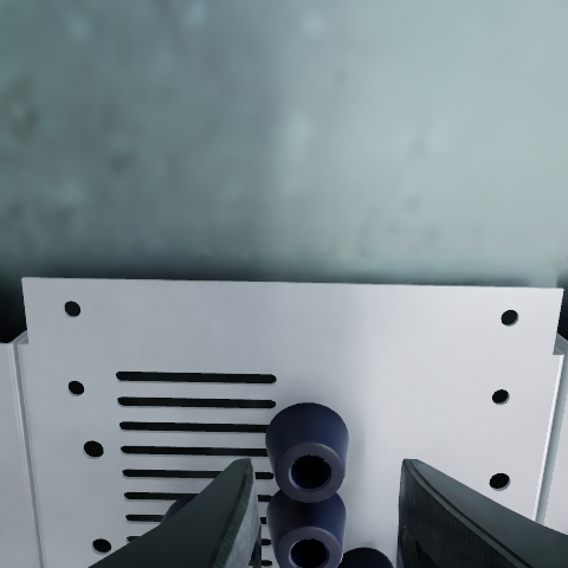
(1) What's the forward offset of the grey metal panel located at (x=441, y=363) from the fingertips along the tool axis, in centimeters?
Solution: Approximately 2.1 centimeters.
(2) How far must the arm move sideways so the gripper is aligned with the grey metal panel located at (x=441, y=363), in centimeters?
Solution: Should be 2.6 centimeters right.
